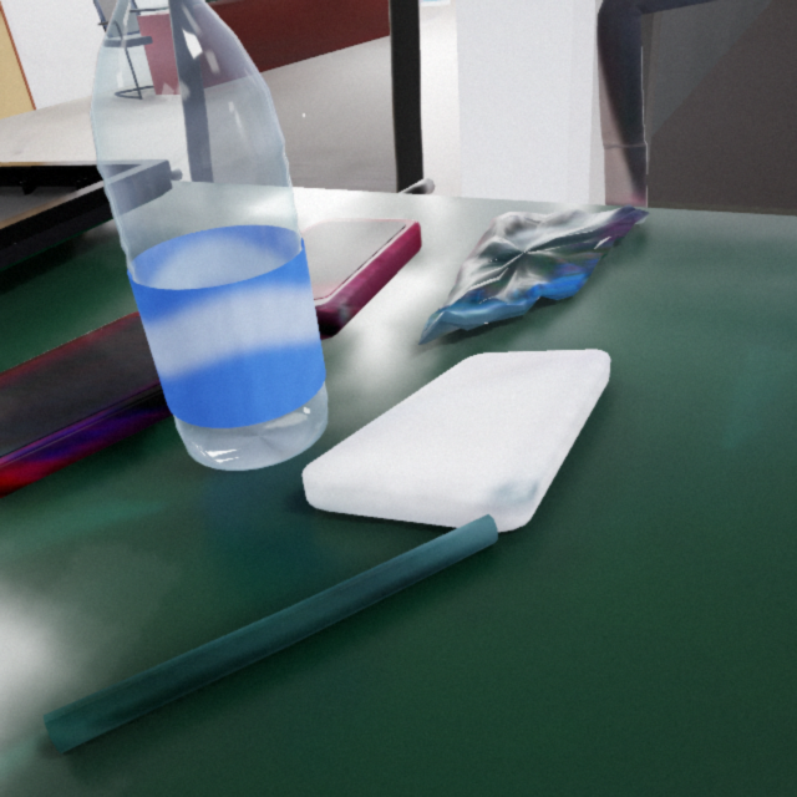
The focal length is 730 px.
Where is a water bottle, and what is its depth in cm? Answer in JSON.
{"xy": [160, 126], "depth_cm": 23.3}
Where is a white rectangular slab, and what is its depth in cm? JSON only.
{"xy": [541, 402], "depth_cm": 30.4}
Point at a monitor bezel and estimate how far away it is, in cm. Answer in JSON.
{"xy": [35, 221], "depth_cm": 51.2}
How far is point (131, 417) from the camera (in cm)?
34.0
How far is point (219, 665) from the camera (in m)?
0.218
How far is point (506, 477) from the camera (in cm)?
26.3
